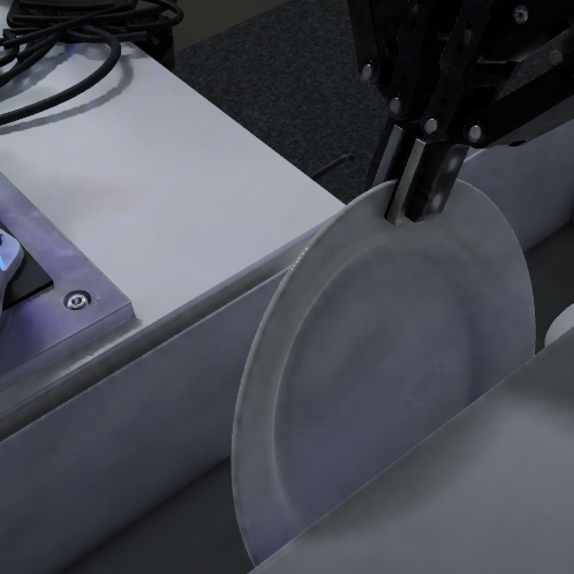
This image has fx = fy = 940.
Seen from the camera, pixel column 344, row 467 lies at a depth of 40 centimeters.
Seen from the camera, pixel column 137, row 286 lies at a depth of 62 centimeters.
Seen from the camera, pixel column 190, row 483 lies at a depth of 58 centimeters.
Seen from the camera, pixel column 161, row 145 lies at a depth of 72 centimeters.
